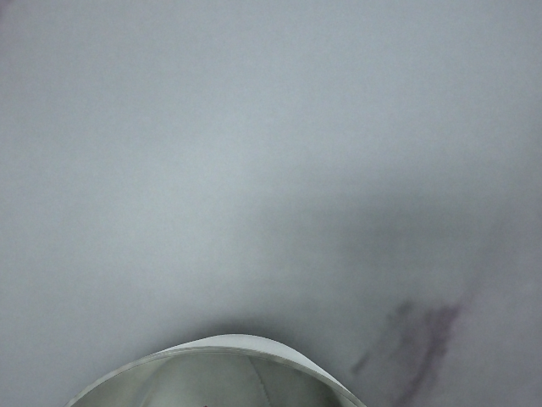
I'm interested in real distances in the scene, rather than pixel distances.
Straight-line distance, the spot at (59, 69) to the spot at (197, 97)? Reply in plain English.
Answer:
Approximately 0.063 metres.
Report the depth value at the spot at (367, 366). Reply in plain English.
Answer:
I'd estimate 0.140 metres.
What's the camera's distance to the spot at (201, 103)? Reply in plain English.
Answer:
It's 0.146 metres away.
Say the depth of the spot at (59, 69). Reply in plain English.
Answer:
Roughly 0.149 metres.
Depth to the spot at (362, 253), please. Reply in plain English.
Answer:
Looks like 0.142 metres.
